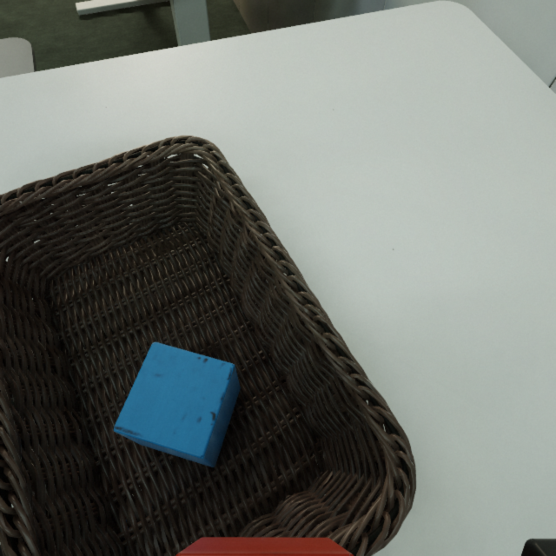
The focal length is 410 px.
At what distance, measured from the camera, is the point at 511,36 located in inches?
21.67

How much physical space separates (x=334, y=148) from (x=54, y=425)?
368mm

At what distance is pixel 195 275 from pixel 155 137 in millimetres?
215

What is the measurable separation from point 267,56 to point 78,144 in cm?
26.0

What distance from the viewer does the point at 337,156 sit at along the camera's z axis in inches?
17.61

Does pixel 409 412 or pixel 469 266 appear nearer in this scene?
pixel 409 412

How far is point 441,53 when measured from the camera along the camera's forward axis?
0.544 meters

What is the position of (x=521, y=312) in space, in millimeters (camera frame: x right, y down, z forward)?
(215, 30, 363)

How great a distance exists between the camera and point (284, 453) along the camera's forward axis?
0.850 ft

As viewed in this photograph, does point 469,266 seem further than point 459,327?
Yes

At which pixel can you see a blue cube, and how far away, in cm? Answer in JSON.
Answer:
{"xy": [175, 396], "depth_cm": 22.0}

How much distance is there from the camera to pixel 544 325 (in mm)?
357

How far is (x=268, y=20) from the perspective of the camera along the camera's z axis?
5.108 feet

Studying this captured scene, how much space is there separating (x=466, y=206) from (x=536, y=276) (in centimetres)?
9.4

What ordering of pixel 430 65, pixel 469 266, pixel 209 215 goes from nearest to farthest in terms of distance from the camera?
pixel 209 215 < pixel 469 266 < pixel 430 65

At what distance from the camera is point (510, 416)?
0.319 meters

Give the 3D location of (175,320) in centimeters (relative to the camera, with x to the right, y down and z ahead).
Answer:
(-7.5, 3.1, 29.9)

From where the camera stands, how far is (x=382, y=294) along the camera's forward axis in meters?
0.367
